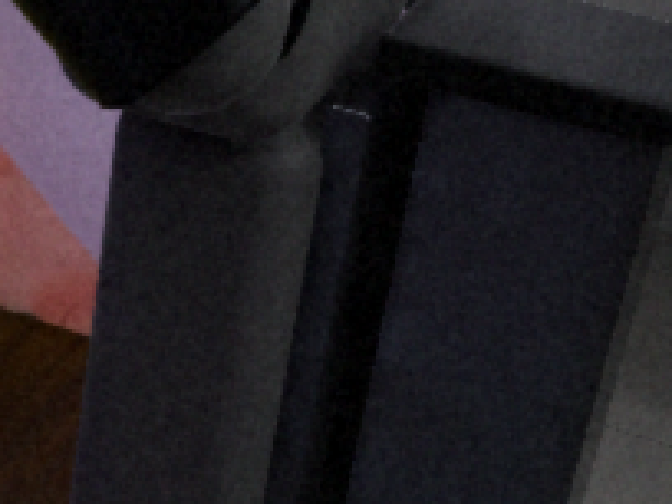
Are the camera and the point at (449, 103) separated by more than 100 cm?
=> no
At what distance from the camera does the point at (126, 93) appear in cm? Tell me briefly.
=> 74.5 cm.
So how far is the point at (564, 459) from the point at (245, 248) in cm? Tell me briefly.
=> ~17.0 cm
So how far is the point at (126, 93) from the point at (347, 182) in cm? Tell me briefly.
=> My estimate is 16.1 cm.
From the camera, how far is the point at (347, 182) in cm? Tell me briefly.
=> Approximately 88.2 cm.
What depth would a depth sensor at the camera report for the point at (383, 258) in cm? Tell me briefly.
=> About 91.0 cm from the camera.
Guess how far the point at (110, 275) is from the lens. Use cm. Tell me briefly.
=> Approximately 90.9 cm.
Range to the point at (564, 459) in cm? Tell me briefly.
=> 91.0 cm.
